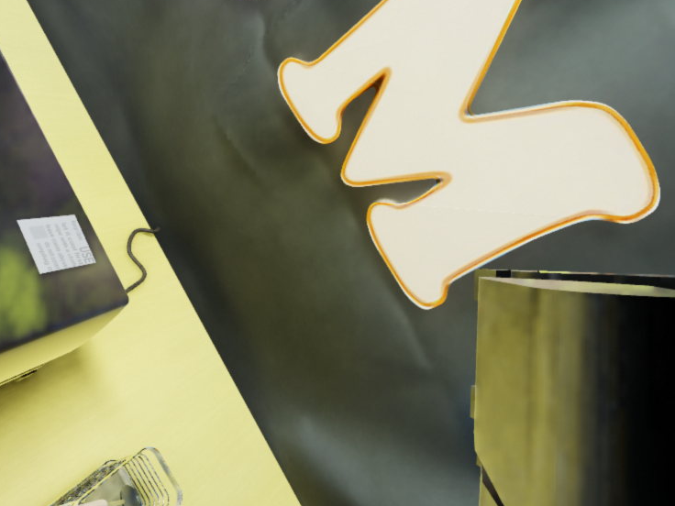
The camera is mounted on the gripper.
Give the depth of the long-handled utensil seen at x=128, y=495 relative to the camera.
(a) 30.0 cm (b) 49.8 cm
b

Give the depth of the surface at x=672, y=143 relative to the camera.
(a) 20.9 cm (b) 39.3 cm
b

Give the depth of the surface at x=13, y=497 relative to the camera.
(a) 44.5 cm (b) 95.7 cm (c) 20.7 cm (d) 9.6 cm
a

Give the depth of the surface at x=61, y=439 relative to the camera.
(a) 164.6 cm (b) 74.4 cm (c) 50.0 cm (d) 110.6 cm
c

Give the depth of the surface at x=64, y=305 relative to the camera.
(a) 23.6 cm (b) 36.7 cm (c) 15.2 cm (d) 9.8 cm
b

Give the depth of the surface at x=374, y=350 relative to the camera.
(a) 21.7 cm (b) 36.9 cm (c) 62.6 cm (d) 12.8 cm
c

Depth estimate for the surface at x=663, y=127, please.
(a) 39.3 cm (b) 130.3 cm (c) 87.4 cm (d) 58.6 cm
a

the camera and the surface at x=206, y=13 more than 30 cm apart?
(a) Yes (b) No
a

